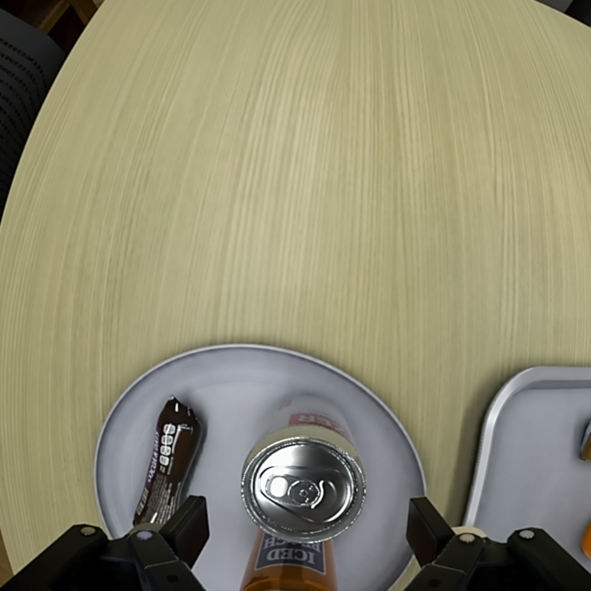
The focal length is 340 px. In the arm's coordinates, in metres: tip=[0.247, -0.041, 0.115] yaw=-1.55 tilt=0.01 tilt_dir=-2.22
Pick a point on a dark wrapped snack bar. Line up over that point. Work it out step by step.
Dark wrapped snack bar: pixel (163, 468)
Where the gripper would land: (309, 448)
Gap right in the image ≈ -0.103 m
Gap up in the image ≈ -0.017 m
Image right, in the arm's axes = (cos(yaw), sin(yaw)) = (cos(-1.55), sin(-1.55)) = (0.021, -1.000)
Image up, in the arm's axes = (-sin(yaw), cos(yaw)) = (1.000, 0.021)
Move = gap right * image right + gap up * image up = -0.103 * (0.021, -1.000) + (-0.017) * (1.000, 0.021) = (-0.019, 0.103) m
Target = tip + move = (0.247, -0.041) + (-0.019, 0.103) = (0.228, 0.062) m
Distance to move = sqrt((-0.019)^2 + 0.103^2) = 0.105 m
Already lined up (within 0.02 m)? 0.105 >= 0.02, so no
